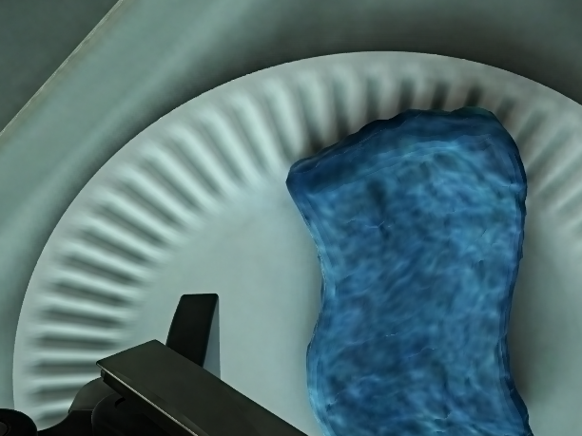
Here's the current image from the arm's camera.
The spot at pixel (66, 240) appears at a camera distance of 24.2 centimetres.
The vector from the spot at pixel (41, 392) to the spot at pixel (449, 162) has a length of 14.8 centimetres.
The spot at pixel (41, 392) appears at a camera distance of 26.1 centimetres.
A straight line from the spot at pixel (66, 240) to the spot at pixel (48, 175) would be 2.0 centimetres long.
